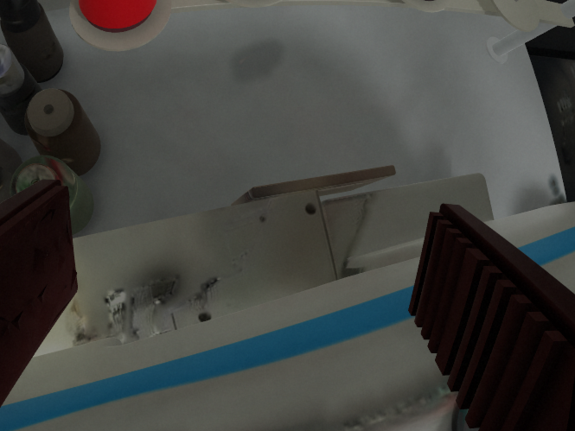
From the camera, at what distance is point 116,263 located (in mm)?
292

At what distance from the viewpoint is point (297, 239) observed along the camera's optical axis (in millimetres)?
333

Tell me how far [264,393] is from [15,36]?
1.105 ft

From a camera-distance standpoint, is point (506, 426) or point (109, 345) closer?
point (506, 426)

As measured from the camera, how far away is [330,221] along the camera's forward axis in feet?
1.124

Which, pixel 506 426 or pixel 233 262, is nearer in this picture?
pixel 506 426

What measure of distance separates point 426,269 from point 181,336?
0.365 ft

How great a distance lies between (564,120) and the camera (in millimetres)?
741

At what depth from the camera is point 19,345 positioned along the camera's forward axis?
5.5 cm

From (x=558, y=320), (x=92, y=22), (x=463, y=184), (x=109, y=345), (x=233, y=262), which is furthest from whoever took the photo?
(x=463, y=184)

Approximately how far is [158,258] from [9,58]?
18.0cm

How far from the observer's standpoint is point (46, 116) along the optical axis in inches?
10.87

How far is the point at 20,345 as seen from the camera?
0.055m

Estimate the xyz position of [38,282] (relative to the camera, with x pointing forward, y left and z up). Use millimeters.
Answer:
(62, 38, -10)

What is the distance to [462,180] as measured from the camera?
38.6 cm

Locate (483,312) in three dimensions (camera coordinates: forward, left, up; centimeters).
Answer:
(5.7, -2.7, -1.3)

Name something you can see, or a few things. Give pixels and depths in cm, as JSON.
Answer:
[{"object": "small dark cylinder", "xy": [20, 32], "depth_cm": 29.5}]

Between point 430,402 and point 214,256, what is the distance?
0.221 meters
